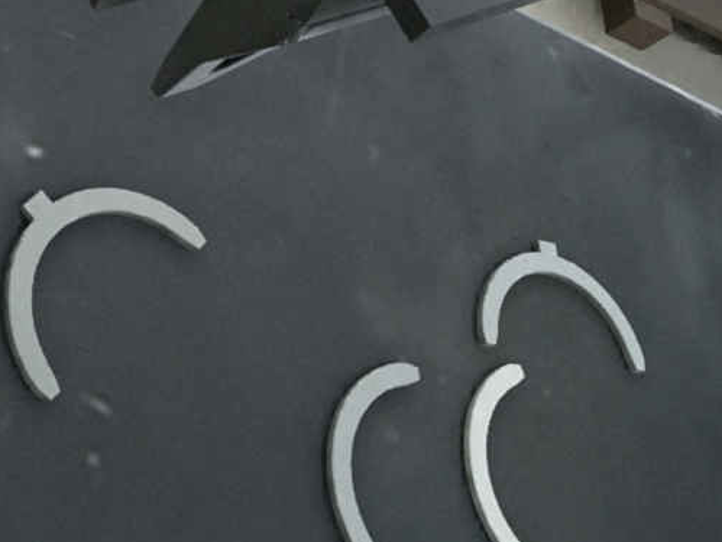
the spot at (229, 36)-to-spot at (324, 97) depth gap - 154 mm
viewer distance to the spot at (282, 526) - 398 mm
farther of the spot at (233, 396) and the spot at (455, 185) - The spot at (455, 185)
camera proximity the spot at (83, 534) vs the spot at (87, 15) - The spot at (83, 534)
